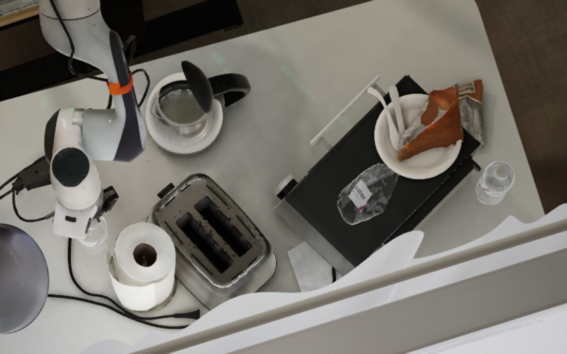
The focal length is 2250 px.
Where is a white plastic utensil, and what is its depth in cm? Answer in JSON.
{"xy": [401, 128], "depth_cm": 443.6}
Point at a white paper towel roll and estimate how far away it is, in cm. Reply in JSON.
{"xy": [151, 247], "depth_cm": 430.1}
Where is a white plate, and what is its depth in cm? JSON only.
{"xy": [419, 164], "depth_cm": 443.6}
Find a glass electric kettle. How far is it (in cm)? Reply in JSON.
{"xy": [178, 117], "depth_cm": 462.3}
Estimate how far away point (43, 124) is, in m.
4.635
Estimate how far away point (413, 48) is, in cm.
470.3
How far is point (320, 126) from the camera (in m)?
4.658
